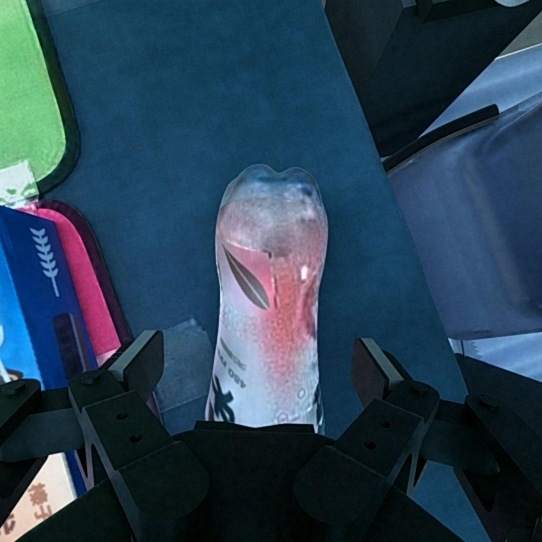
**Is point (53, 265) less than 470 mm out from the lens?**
yep

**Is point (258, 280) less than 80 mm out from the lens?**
nope

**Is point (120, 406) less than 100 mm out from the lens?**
yep

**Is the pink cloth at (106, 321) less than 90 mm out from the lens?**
nope

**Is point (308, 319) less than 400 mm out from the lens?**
yep

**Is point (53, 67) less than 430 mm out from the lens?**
yep

